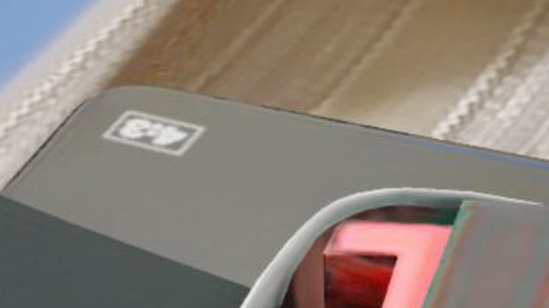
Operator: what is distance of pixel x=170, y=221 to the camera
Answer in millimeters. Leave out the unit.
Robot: 661
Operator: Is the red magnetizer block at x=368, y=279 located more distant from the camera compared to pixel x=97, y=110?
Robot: no
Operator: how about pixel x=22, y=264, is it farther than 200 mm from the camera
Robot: yes
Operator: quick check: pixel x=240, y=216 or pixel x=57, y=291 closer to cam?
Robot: pixel x=57, y=291
